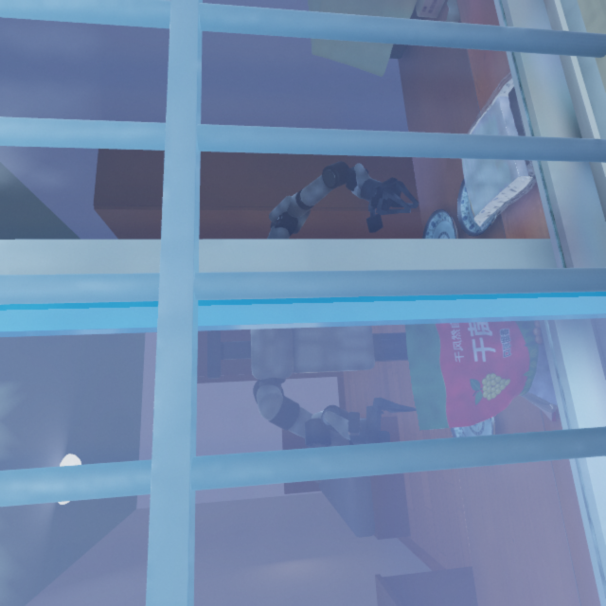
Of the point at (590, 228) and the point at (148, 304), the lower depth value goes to the point at (148, 304).
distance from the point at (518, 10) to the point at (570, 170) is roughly 24 centimeters
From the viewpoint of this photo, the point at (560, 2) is 49 centimeters away.
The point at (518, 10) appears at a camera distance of 50 centimeters.
